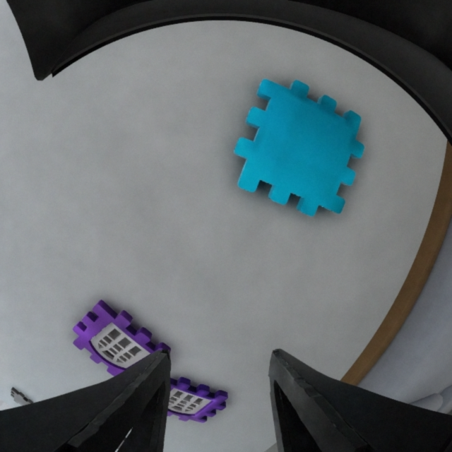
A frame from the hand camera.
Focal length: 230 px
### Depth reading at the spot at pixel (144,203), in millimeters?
93 mm

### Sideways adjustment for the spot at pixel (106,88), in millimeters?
51 mm to the left

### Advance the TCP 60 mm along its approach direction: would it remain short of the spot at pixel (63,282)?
no

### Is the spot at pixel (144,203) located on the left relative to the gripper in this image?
yes

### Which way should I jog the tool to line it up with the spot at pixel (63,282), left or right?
left

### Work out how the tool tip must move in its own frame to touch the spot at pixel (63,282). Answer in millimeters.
87 mm to the left, 22 mm up, 24 mm forward

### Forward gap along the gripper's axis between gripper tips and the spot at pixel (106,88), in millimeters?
16 mm

